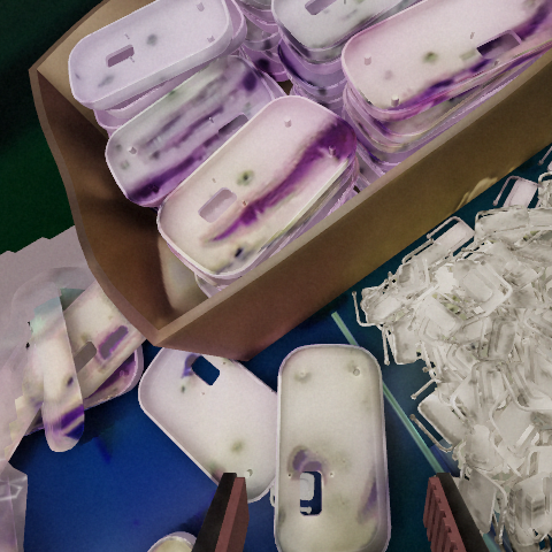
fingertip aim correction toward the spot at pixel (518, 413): right by 0.07 meters, then up by 0.01 meters
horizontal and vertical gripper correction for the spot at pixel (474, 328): right by 0.06 meters, then up by 0.04 meters
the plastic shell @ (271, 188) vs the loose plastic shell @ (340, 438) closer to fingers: the loose plastic shell
